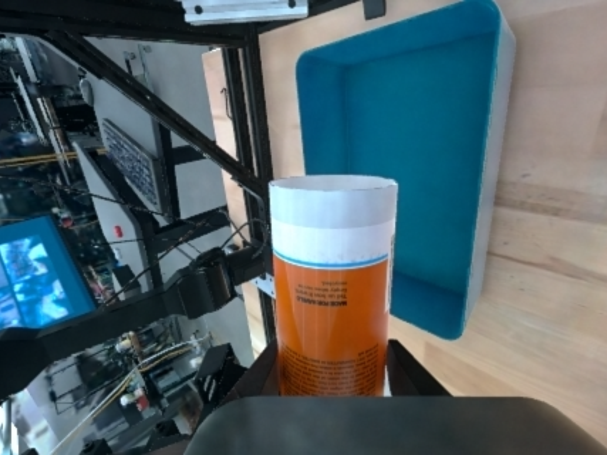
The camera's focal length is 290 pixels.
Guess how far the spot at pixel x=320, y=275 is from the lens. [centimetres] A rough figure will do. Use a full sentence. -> The spot at pixel x=320, y=275 has a depth from the camera of 10 cm.
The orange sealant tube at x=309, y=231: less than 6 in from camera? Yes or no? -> Yes.
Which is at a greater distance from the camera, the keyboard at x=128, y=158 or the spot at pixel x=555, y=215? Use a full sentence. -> Between the spot at pixel x=555, y=215 and the keyboard at x=128, y=158, the one that lies farther from the camera is the keyboard at x=128, y=158.
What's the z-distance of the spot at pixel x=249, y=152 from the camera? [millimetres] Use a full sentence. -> The spot at pixel x=249, y=152 appears at a camera distance of 509 mm.
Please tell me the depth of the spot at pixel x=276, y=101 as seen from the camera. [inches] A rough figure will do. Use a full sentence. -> Along the camera's viewing axis, the spot at pixel x=276, y=101 is 17 in out.
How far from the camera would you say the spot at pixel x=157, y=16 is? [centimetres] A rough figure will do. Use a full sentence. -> The depth of the spot at pixel x=157, y=16 is 33 cm.
